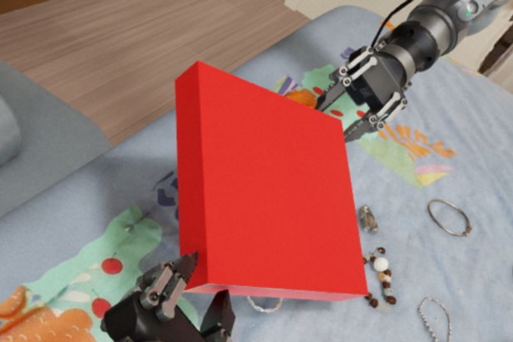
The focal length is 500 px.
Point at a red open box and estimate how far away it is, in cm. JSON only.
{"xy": [262, 215], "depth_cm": 44.0}
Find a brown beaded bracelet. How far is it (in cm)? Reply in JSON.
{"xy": [380, 304], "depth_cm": 57.4}
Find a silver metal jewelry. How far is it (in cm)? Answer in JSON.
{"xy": [367, 217], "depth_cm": 67.1}
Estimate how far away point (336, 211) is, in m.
0.514
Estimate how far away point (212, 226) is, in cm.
39.9
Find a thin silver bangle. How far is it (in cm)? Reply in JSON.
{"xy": [468, 221], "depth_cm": 74.2}
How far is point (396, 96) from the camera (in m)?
0.606
